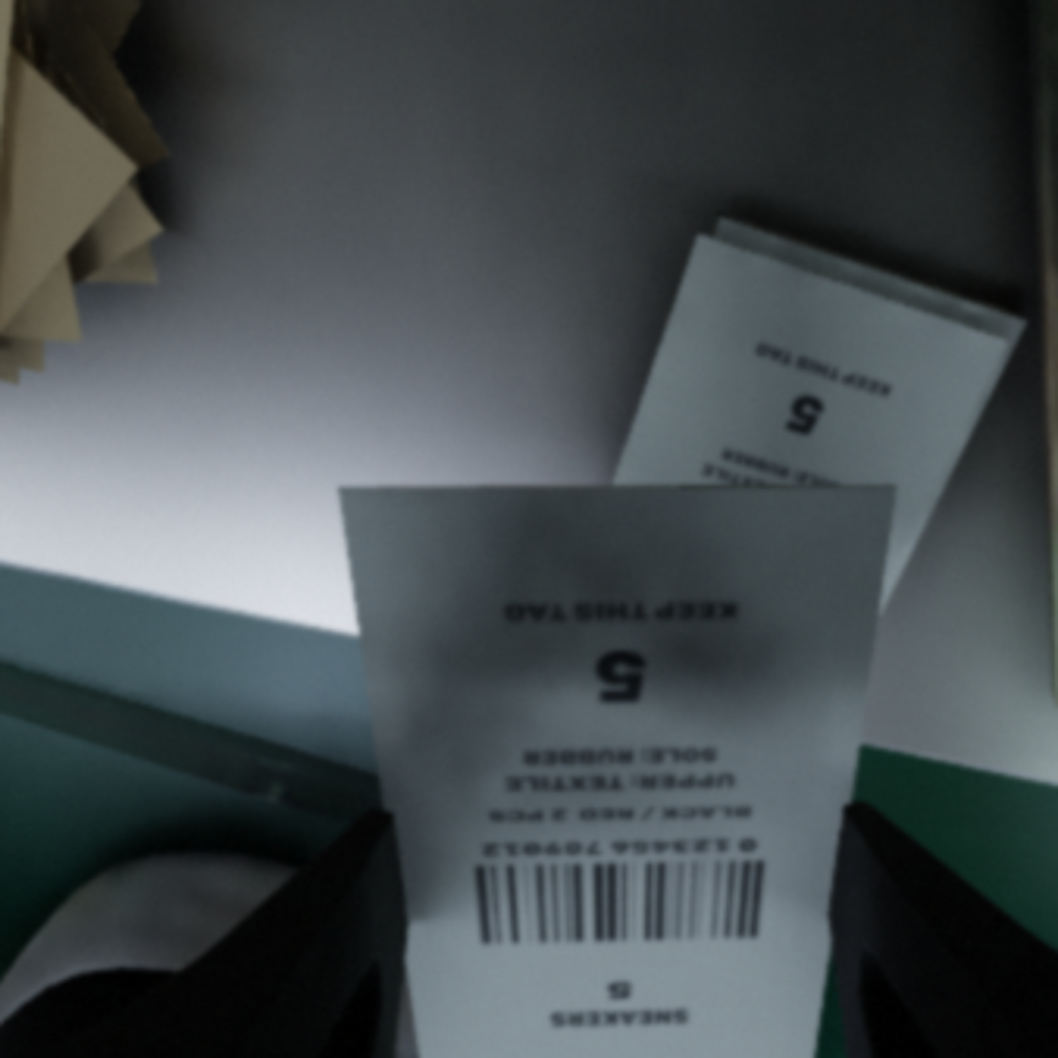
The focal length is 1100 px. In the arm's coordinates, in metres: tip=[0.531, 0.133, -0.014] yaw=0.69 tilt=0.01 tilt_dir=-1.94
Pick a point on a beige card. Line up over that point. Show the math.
Beige card: pixel (32, 226)
Going straight down, the gripper lands at: (618, 559)
Error right in the picture ≈ -0.065 m
Error up in the picture ≈ 0.053 m
Picture right, in the arm's axes = (cos(yaw), sin(yaw)) = (cos(0.69), sin(0.69)) = (0.771, 0.637)
Picture up, in the arm's axes = (-sin(yaw), cos(yaw)) = (-0.637, 0.771)
Move = error right × picture right + error up × picture up = -0.065 × (0.771, 0.637) + 0.053 × (-0.637, 0.771) = (-0.084, -0.001) m
Goal = tip + move = (0.531, 0.133) + (-0.084, -0.001) = (0.447, 0.132) m
Length of the move = √((-0.084)² + (-0.001)²) = 0.084 m
Lined up before the move (within 0.02 m)? 0.084 ≥ 0.02, so no
